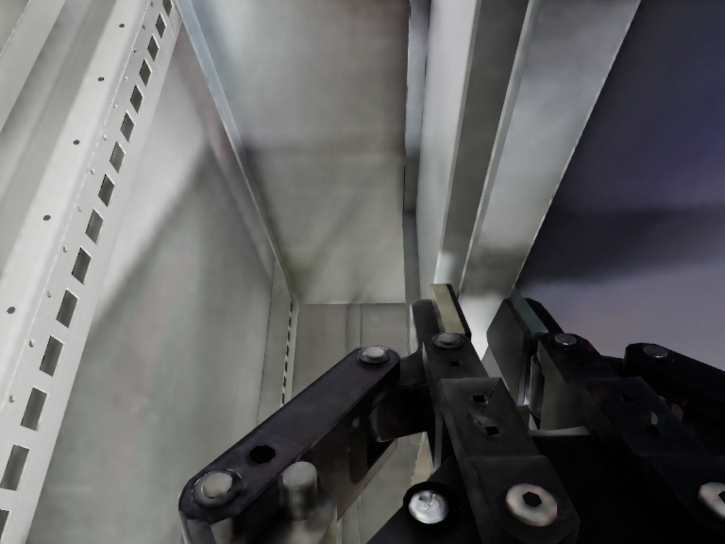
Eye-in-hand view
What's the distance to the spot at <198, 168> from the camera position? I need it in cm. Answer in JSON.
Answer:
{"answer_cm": 52.1}
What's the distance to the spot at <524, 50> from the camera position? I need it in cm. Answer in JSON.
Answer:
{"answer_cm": 7.7}
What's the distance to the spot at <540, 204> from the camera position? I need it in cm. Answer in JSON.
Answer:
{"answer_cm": 10.9}
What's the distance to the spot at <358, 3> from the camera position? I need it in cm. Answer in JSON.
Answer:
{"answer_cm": 40.9}
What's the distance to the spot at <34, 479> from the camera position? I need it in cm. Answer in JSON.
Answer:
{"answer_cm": 22.8}
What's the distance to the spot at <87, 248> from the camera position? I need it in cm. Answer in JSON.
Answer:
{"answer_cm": 27.1}
